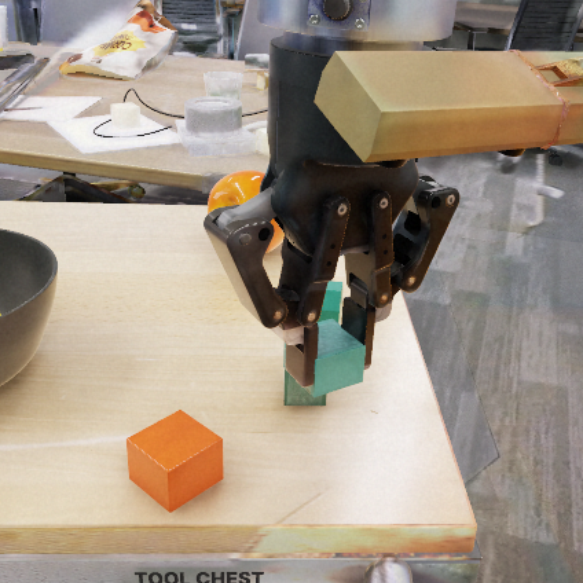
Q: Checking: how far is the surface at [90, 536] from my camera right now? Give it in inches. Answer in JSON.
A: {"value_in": 15}
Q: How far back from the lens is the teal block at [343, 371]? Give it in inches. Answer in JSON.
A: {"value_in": 16}
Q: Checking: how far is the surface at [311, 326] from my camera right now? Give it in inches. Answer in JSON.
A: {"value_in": 15}
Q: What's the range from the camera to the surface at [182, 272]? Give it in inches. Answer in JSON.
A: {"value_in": 25}
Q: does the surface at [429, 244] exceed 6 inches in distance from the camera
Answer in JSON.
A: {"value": true}
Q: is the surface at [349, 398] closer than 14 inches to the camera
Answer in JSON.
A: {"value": false}
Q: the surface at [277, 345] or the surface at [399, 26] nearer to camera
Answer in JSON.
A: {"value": "surface at [399, 26]"}
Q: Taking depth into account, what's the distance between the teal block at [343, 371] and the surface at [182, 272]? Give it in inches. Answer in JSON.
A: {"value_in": 11}
